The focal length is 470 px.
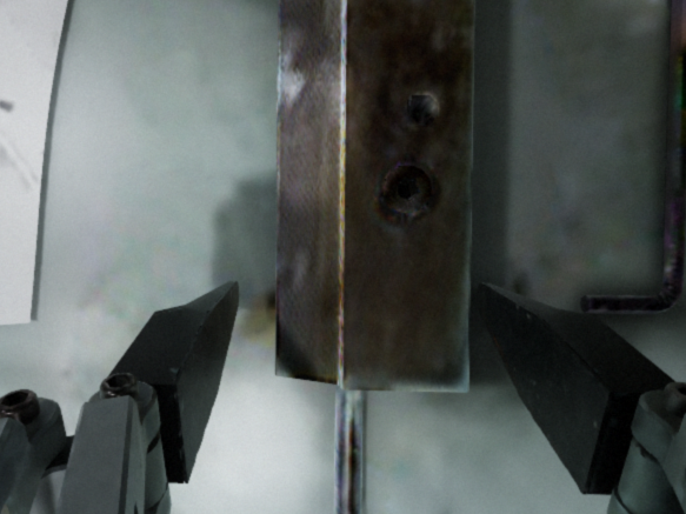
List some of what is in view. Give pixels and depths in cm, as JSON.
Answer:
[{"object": "black hex key", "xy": [675, 241], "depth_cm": 14.8}, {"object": "rusty perforated metal bar", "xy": [393, 213], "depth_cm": 10.8}]

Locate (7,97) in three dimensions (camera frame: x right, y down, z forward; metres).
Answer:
(-0.106, -0.050, 0.138)

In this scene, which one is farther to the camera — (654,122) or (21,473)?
(654,122)

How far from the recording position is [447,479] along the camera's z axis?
150 millimetres

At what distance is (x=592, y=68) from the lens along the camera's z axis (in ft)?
0.496

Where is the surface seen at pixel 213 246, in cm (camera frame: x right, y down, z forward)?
(-4.2, -0.3, 14.5)

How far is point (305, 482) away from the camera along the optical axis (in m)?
0.148

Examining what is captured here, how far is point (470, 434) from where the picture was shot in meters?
0.150

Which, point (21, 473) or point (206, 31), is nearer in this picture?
point (21, 473)

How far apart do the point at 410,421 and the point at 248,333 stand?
0.057 meters

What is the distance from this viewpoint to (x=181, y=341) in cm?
8.5

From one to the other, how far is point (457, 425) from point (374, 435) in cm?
2.6

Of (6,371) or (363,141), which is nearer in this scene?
(363,141)

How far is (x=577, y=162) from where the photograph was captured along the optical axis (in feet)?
0.497

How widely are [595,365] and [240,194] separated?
4.09 inches

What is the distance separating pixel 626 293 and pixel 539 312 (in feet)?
0.219

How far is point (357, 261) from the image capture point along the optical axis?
108mm

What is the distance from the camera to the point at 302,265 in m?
0.115
